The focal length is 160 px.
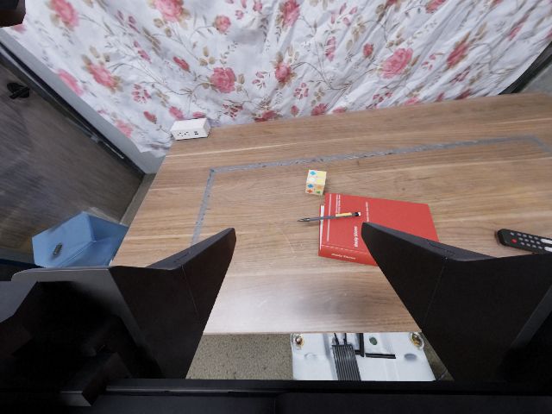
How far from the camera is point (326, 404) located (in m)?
0.024

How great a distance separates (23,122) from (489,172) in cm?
231.5

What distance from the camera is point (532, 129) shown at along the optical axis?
0.520 metres

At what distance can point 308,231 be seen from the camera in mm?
415

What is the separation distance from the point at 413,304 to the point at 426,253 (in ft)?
0.086

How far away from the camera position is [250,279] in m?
0.369

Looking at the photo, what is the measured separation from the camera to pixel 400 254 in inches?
2.97

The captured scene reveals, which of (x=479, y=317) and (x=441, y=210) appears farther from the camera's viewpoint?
(x=441, y=210)

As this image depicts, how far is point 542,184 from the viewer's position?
41.9 cm

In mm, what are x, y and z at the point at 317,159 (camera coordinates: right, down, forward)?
(143, -164, 548)

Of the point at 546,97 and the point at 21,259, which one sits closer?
the point at 546,97

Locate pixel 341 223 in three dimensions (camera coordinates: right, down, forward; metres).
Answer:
(0.156, 0.040, 0.377)

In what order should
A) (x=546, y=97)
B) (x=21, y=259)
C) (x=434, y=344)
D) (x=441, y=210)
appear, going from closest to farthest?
(x=434, y=344) → (x=441, y=210) → (x=546, y=97) → (x=21, y=259)

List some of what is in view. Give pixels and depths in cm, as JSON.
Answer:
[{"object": "puzzle cube", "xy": [319, 176], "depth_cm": 44.4}, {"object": "black tv remote", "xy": [517, 241], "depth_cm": 33.7}, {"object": "white socket box", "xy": [179, 133], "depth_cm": 65.8}]

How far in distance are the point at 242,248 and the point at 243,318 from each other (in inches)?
5.81

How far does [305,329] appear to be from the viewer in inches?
12.27

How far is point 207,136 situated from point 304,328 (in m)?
0.734

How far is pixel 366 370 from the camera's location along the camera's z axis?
0.635 metres
